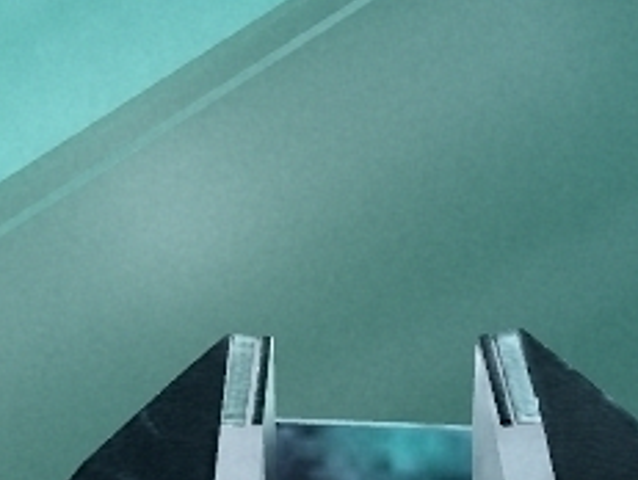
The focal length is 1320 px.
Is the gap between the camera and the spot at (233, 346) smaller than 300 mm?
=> yes
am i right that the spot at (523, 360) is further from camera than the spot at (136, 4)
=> no
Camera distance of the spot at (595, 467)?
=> It's about 146 mm away.
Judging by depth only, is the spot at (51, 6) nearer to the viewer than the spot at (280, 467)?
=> no
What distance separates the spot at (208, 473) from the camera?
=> Roughly 145 mm from the viewpoint.
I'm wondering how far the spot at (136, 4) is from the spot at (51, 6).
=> It's about 15 mm.
